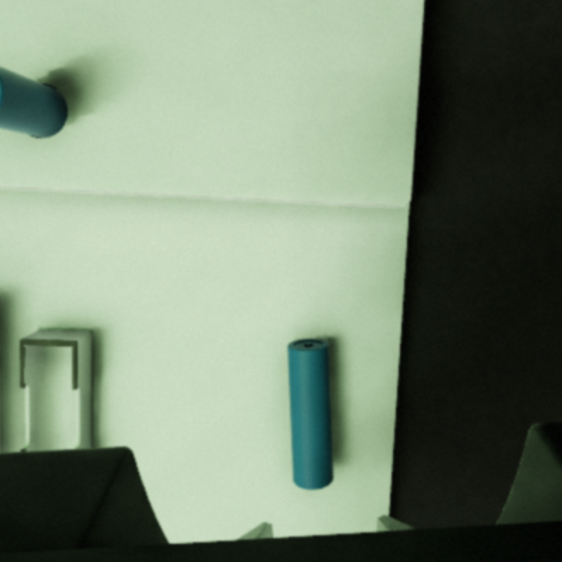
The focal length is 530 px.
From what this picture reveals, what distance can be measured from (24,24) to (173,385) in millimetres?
127

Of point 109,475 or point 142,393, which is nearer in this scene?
point 109,475

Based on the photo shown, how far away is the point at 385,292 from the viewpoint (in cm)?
18.9

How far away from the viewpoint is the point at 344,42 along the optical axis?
16.2 cm

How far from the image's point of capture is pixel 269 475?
0.662 feet

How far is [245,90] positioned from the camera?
16.5 cm

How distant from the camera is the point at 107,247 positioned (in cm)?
18.9

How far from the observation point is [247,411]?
0.198m

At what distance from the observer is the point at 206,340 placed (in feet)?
0.636

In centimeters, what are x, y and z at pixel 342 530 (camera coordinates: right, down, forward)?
(2.4, 9.3, 20.5)

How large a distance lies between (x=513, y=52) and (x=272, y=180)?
99mm

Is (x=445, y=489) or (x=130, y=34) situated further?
(x=445, y=489)

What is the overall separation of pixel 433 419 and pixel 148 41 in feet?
0.545

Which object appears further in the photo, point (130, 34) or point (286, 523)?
point (286, 523)

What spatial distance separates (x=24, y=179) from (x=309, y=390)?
11.4 cm

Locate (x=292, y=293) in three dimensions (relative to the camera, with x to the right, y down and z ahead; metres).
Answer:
(0.004, 0.004, 0.190)

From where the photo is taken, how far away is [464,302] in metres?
0.195

